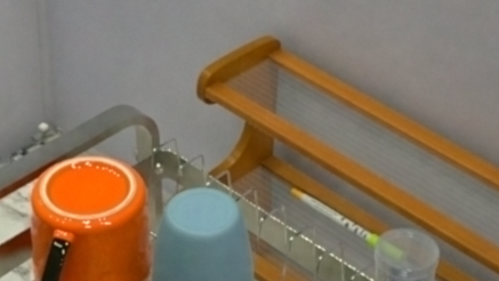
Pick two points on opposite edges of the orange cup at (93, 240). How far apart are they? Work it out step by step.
Actual size ≈ 8.4 cm
Edge pixels: (33, 245), (149, 236)
Apparent size = √((149 - 33)² + (245 - 236)²) = 116 px
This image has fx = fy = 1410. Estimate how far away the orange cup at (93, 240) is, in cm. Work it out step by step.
Distance = focal length · actual size / apparent size = 1410 · 8.4 / 116 = 102.1 cm
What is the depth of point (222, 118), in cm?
153.7
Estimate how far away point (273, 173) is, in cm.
145.9
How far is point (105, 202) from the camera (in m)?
1.008
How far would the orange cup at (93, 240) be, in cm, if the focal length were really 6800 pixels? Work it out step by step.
Distance = focal length · actual size / apparent size = 6800 · 8.4 / 116 = 492.4 cm
